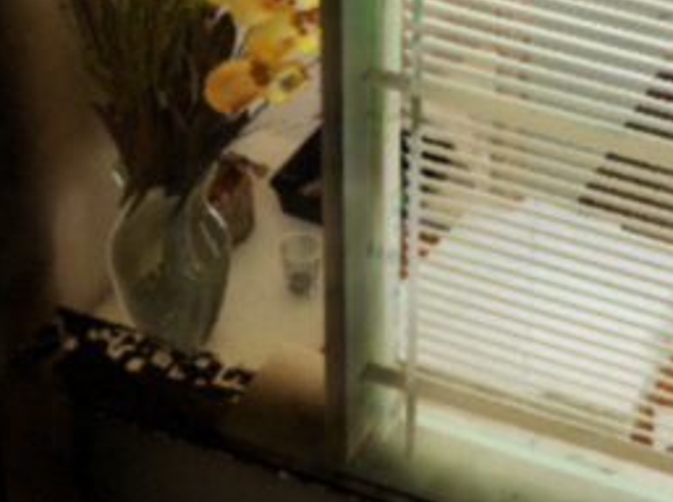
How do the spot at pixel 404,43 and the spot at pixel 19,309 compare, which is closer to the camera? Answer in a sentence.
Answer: Checking the spot at pixel 404,43 against the spot at pixel 19,309, the one with less depth is the spot at pixel 19,309.
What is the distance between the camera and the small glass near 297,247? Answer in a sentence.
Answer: The camera is separated from the small glass near 297,247 by 8.2 feet.
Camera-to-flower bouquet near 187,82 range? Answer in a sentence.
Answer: The flower bouquet near 187,82 sits 7.2 feet from the camera.
